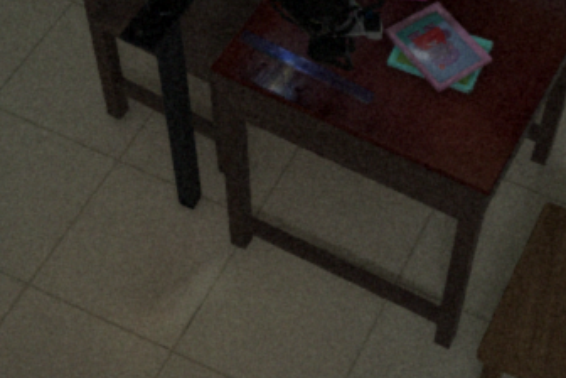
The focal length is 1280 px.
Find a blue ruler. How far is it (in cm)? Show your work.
Pixel: (290, 58)
Opposite edges: (241, 34), (372, 99)
Size in pixels = √((372 − 241)² + (99 − 34)²) = 146 px
Actual size ≈ 31.0 cm
Depth = focal length × actual size / size in pixels = 1280 × 31.0 / 146 = 271.8 cm
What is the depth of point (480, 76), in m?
2.611
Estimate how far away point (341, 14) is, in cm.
227.0
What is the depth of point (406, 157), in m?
2.484
